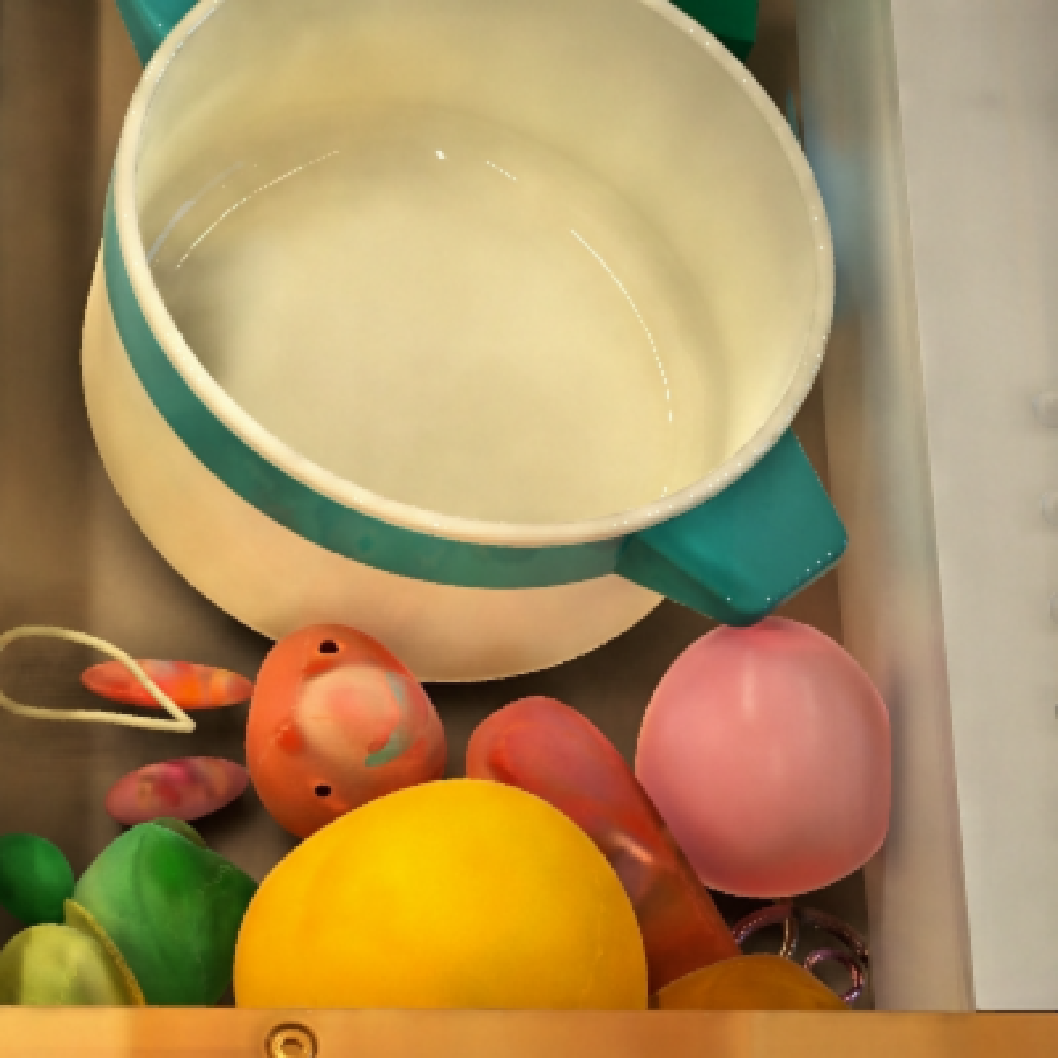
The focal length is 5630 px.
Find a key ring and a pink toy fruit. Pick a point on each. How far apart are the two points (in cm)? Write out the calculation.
Key ring: pixel (784, 916), depth ≈ 94.2 cm
Pink toy fruit: pixel (768, 755), depth ≈ 91.1 cm
Gap across the image ≈ 2.9 cm
Depth gap = 94.2 − 91.1 = 3.1 cm
Distance = √(gap across the image² + depth gap²) = √(2.9² + 3.1²) = 4.2 cm
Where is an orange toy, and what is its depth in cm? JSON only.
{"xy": [324, 747], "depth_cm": 91.5}
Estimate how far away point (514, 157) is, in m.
1.011
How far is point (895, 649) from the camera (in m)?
0.919
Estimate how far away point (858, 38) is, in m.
0.971
